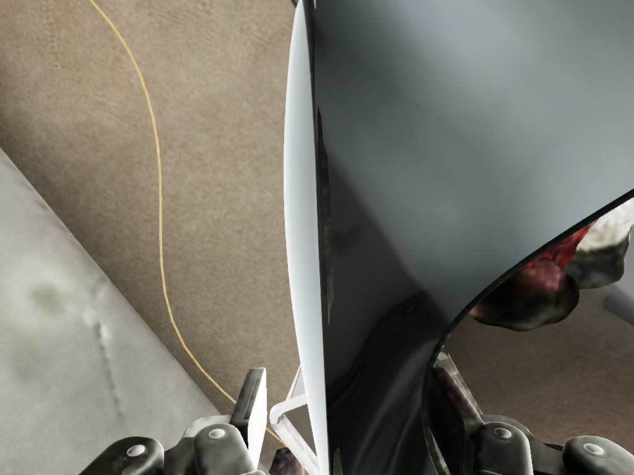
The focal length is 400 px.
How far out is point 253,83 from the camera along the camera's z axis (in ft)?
2.091

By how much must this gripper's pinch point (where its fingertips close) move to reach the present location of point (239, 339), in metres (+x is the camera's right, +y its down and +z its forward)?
(-0.173, 0.156, 0.686)

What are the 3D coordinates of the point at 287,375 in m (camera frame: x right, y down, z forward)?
(-0.063, 0.297, 0.862)

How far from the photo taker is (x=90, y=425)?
1.597ft

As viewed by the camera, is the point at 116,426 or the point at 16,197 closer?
the point at 116,426

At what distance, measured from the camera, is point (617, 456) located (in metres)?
0.092

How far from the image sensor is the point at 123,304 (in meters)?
0.664

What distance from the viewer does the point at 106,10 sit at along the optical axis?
2.026 ft

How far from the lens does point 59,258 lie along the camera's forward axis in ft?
1.918

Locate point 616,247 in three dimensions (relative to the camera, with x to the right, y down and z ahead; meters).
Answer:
(0.331, 0.011, 0.445)

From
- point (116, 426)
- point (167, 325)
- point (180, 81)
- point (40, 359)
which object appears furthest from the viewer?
point (167, 325)

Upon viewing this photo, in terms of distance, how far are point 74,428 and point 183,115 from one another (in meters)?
0.474

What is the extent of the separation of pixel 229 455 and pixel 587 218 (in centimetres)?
11.0

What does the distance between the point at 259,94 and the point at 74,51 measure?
0.305m

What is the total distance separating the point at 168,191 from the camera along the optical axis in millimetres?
724

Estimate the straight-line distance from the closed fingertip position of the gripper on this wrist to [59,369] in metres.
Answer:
0.476

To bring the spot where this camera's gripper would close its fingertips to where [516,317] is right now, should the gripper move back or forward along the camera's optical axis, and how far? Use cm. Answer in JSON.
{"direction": "forward", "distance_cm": 25.1}

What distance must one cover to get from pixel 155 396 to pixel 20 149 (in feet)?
1.649

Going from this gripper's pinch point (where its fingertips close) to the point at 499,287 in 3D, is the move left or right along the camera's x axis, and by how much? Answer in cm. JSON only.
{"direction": "right", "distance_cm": 16.7}

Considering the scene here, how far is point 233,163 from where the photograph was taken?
69.2 cm

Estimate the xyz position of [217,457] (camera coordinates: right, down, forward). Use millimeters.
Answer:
(-23, 50, 92)

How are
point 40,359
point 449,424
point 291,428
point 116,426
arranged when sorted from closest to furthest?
point 449,424 → point 40,359 → point 116,426 → point 291,428

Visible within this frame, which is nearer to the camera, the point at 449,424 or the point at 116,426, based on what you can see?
the point at 449,424

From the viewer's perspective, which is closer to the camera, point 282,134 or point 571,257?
point 571,257

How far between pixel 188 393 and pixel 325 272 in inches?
26.50

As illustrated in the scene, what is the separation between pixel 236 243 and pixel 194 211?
0.309 feet

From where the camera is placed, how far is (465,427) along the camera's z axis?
11.0cm
